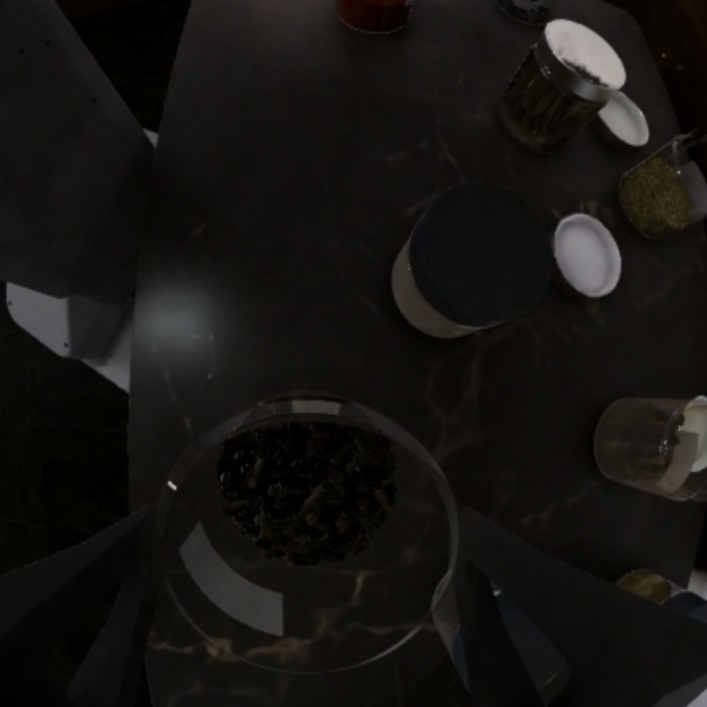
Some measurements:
(1) How far away from the viewer does the cinnamon jar at x=677, y=434 sit? Roughly is fine. Say it as you would aloud.
Solution: twenty-two centimetres
(2) What's the image-vertical offset of the steel lid jar at x=561, y=115 from the gripper's line in the wrist camera? Roughly is fine. Say it as you would aloud.
Solution: up seventeen centimetres
(3) Before grasping the cinnamon jar at x=677, y=434, does the gripper need to go left? Reply YES or NO.
Solution: NO
(4) Does the TCP fall short of the steel lid jar at x=561, y=115 after 60 centimetres along its heading? Reply YES or NO.
Solution: NO
(5) what sideways move puts the gripper in line with the steel lid jar at x=561, y=115? Roughly is fine. Say it as you would aloud.
Solution: right twenty-one centimetres
